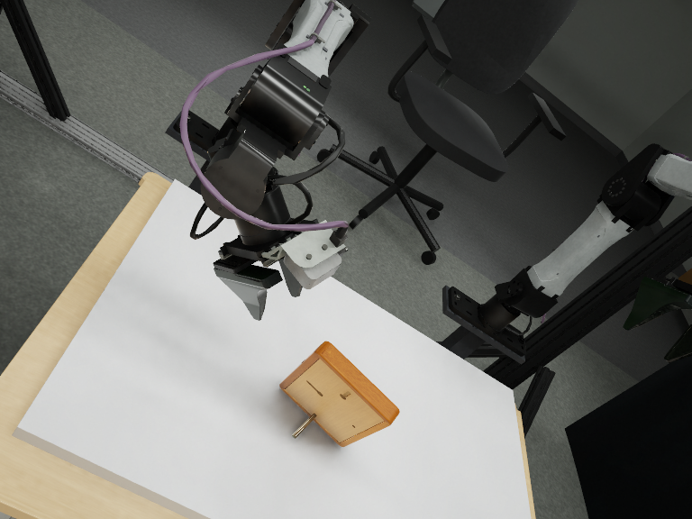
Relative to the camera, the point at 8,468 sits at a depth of 25.2 inches.
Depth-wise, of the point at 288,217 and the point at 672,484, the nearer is the point at 288,217.
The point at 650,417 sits 86.3 inches from the camera.
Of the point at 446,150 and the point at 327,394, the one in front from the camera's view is the point at 327,394.
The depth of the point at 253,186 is 23.2 inches.
